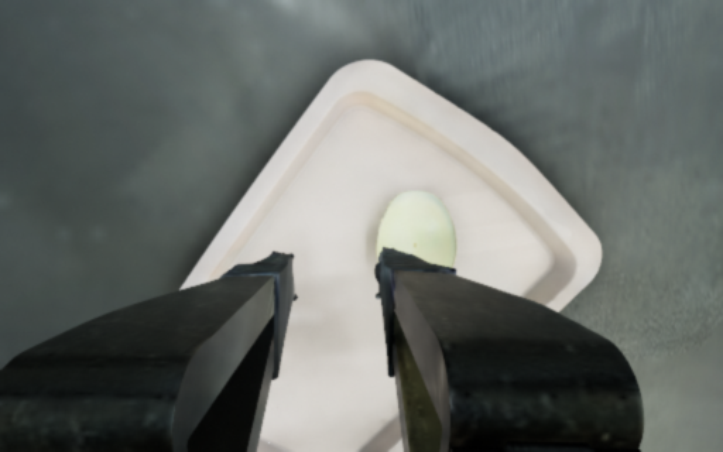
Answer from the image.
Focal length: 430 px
From where this photo was taken, how far away is the point at [252, 69]? Give it in m. Answer in a sentence.
The distance between the lens and the point at [252, 69] is 0.175m.
From where this photo was taken, how far away is the point at [188, 212]? Give it in m. Answer in a sentence.
The distance between the lens and the point at [188, 212] is 0.200m.
From where this photo was taken, how far away is the point at [617, 0]? Give it in m. Answer in a sentence.
The distance between the lens and the point at [617, 0] is 0.165m.
From where this photo was taken, how far away is the point at [424, 192]? Give it in m. Answer in a sentence.
The distance between the lens and the point at [424, 192] is 0.191m.
From where this photo was taken, how far away is the point at [75, 192]? Give it in m. Answer in a sentence.
The distance between the lens and the point at [75, 192] is 0.196m.
From where this photo was taken, how far away is the point at [441, 71]? Give it in m. Answer in a sentence.
The distance between the lens and the point at [441, 71] is 0.175m.
If I drew a straight line from the point at [188, 212] to the point at [617, 0], how long would it be? Give it in m. Answer in a sentence.
The direct distance between the point at [188, 212] and the point at [617, 0] works out to 0.200m.
